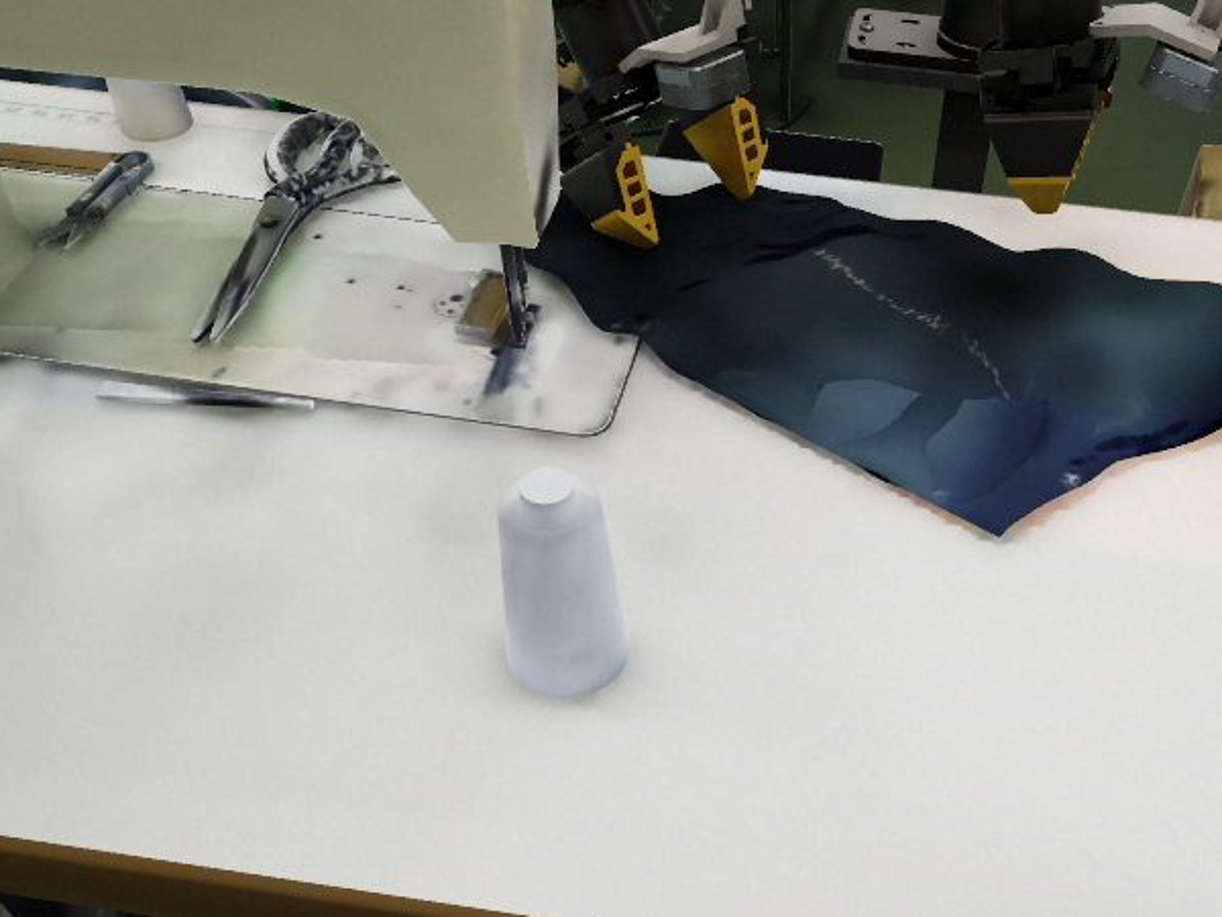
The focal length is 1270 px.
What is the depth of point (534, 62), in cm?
63.1
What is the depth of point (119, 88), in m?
0.860
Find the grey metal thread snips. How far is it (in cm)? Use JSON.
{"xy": [106, 192], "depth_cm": 82.6}
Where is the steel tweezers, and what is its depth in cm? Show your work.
Pixel: (121, 392)
Opposite edges: (99, 391), (311, 401)
Size in the image = √((311 - 99)² + (401 - 391)²) = 212 px
Actual size ≈ 11.6 cm
Distance from the camera = focal length · actual size / size in the image = 1270 · 11.6 / 212 = 69.5 cm
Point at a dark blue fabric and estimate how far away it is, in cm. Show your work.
Pixel: (931, 308)
Opposite edges: (566, 286), (1213, 432)
Size in the image = √((1213 - 566)² + (432 - 286)²) = 663 px
Actual size ≈ 39.3 cm
Distance from the camera = focal length · actual size / size in the image = 1270 · 39.3 / 663 = 75.3 cm
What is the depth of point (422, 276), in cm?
79.9
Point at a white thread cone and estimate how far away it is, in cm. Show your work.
Pixel: (581, 657)
Opposite edges: (503, 586), (616, 578)
Size in the image = √((616 - 503)² + (586 - 578)²) = 113 px
Actual size ≈ 4.9 cm
Distance from the camera = focal length · actual size / size in the image = 1270 · 4.9 / 113 = 55.1 cm
